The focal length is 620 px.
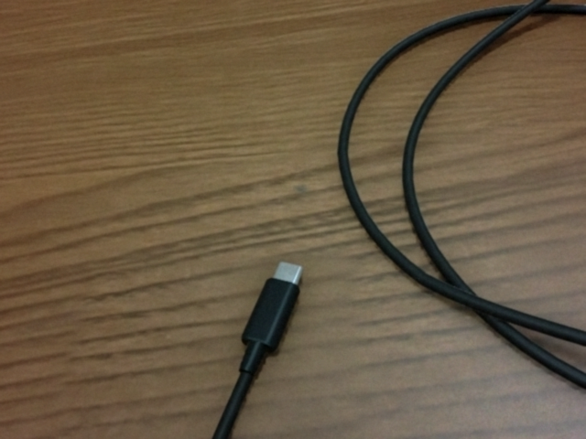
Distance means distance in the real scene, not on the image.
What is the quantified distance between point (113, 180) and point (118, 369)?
0.082 metres

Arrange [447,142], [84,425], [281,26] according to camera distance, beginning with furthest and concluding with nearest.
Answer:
[281,26] > [447,142] > [84,425]

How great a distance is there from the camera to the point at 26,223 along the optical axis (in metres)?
0.234

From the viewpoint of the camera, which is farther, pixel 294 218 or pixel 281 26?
pixel 281 26

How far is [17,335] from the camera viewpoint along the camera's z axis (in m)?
0.203

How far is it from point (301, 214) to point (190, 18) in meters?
0.142

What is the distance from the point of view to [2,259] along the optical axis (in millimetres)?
224

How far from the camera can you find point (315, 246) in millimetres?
210

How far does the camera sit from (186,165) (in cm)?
24.3

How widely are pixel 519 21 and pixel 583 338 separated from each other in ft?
0.492

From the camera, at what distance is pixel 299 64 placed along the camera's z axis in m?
0.273

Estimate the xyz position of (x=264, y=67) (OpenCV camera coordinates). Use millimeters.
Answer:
(-13, -68, 275)

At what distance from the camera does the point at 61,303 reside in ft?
0.684

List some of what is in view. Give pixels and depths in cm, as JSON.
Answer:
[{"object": "black charging cable", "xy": [548, 327], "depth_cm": 17.0}, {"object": "small black usb plug", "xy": [280, 293], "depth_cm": 19.1}]

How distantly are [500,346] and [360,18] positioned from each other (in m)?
0.173

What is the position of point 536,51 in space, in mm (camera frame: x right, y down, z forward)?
(101, -70, 259)

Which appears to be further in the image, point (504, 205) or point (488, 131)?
point (488, 131)

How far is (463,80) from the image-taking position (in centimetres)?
25.4
